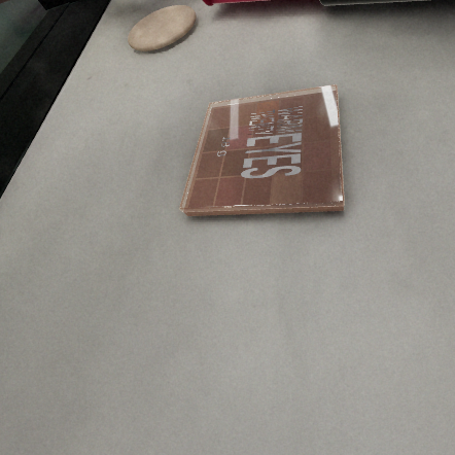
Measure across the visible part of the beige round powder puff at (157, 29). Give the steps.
True span ≈ 9.0 cm
Opposite edges: (128, 44), (194, 11)
Span in pixels = sqrt((194 - 128)^2 + (44 - 11)^2) = 74 px
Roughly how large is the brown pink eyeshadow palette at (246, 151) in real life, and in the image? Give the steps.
True span ≈ 10.4 cm
Opposite edges: (194, 154), (340, 147)
Span in pixels = sqrt((340 - 194)^2 + (154 - 147)^2) = 146 px
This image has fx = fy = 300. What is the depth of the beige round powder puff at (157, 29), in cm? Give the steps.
Depth = focal length * true span / span in pixels = 300 * 9.0 / 74 = 36.5 cm
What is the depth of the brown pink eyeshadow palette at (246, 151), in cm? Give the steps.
Depth = focal length * true span / span in pixels = 300 * 10.4 / 146 = 21.4 cm
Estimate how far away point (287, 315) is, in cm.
15.7
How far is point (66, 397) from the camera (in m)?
0.163
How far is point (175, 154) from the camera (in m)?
0.249
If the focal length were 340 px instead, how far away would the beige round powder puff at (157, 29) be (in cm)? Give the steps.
Depth = focal length * true span / span in pixels = 340 * 9.0 / 74 = 41.4 cm
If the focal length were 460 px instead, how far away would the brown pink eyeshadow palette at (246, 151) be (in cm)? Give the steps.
Depth = focal length * true span / span in pixels = 460 * 10.4 / 146 = 32.8 cm
